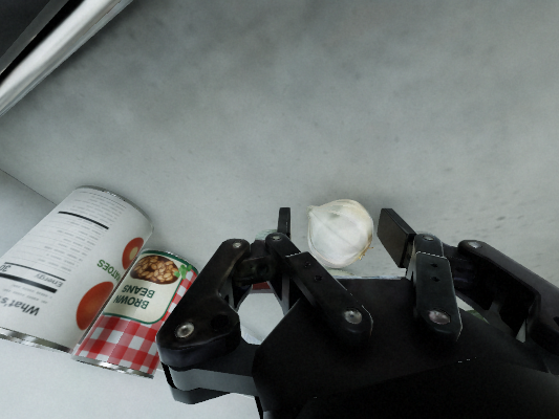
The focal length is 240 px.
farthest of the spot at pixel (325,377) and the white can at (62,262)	the white can at (62,262)
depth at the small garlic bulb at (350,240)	14.3 cm
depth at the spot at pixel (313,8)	9.4 cm
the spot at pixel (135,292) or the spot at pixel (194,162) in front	the spot at pixel (194,162)
